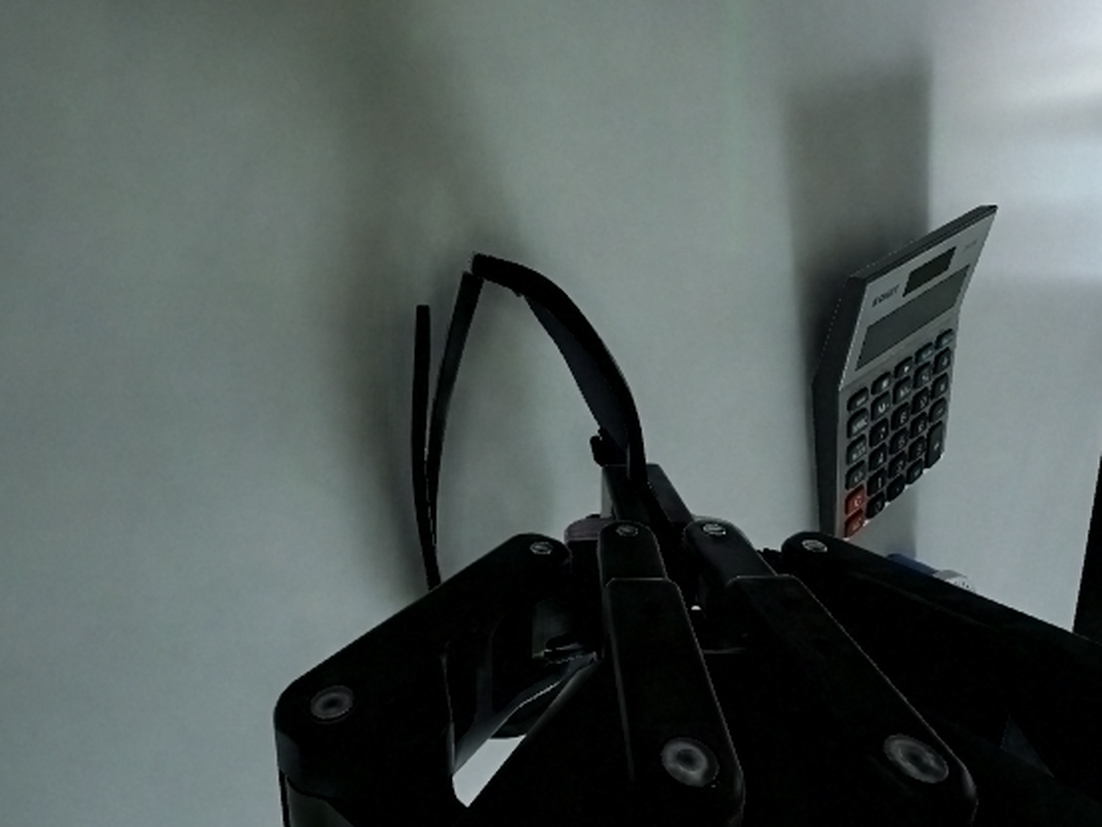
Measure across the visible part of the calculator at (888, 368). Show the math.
Actual size ≈ 13.9 cm
Edge pixels: (852, 535), (917, 239)
Size in pixels = √((917 - 852)² + (535 - 239)²) = 303 px
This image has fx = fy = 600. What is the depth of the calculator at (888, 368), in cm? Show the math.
Depth = focal length · actual size / size in pixels = 600 · 13.9 / 303 = 27.5 cm
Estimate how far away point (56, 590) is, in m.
0.126
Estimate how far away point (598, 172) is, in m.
0.178
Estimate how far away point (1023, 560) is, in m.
0.467
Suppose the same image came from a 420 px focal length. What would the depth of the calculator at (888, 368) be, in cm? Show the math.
Depth = focal length · actual size / size in pixels = 420 · 13.9 / 303 = 19.3 cm
